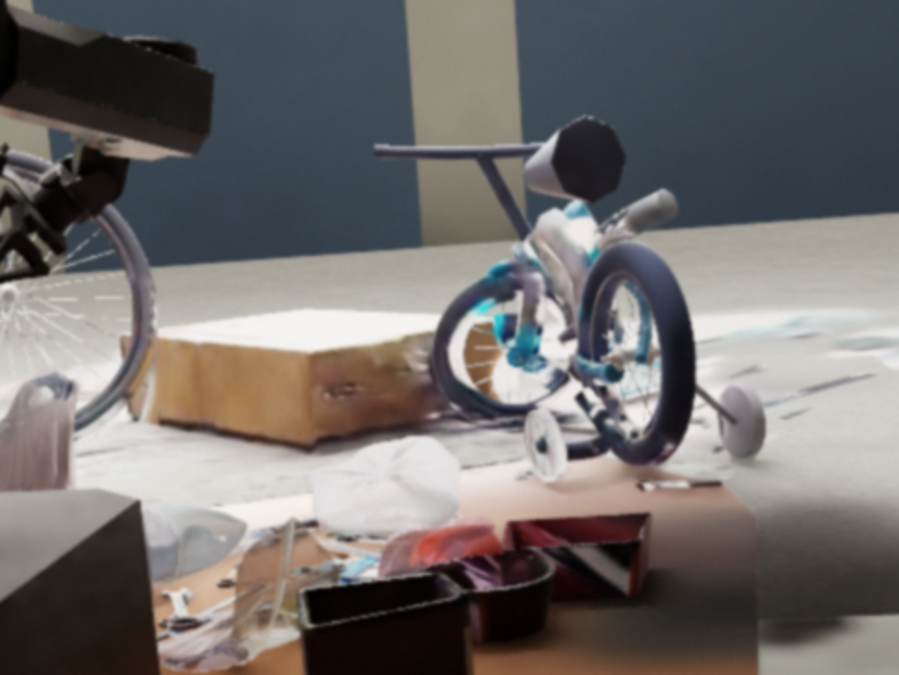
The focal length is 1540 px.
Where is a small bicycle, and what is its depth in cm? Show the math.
Location: (573, 260)
Endpoints: (531, 144), (617, 457)
Apparent size = √((617 - 531)² + (457 - 144)²) = 325 px
True size ≈ 54.7 cm
Distance = focal length × true size / apparent size = 1540 × 54.7 / 325 = 259.2 cm
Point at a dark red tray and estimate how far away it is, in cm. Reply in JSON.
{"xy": [605, 570], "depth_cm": 188.0}
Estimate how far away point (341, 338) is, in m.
3.17
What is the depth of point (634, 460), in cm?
254.5
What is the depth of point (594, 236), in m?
2.64
